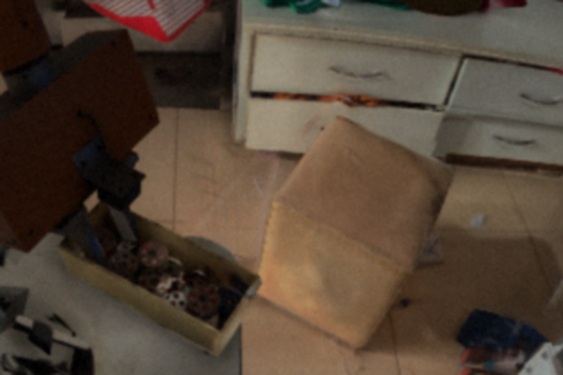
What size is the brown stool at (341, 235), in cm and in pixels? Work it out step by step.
True span ≈ 45.4 cm
Edge pixels: (301, 317), (391, 138)
Apparent span = √((391 - 301)² + (317 - 138)²) = 200 px
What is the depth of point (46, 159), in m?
0.35
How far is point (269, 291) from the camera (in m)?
1.32
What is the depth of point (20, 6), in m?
0.31
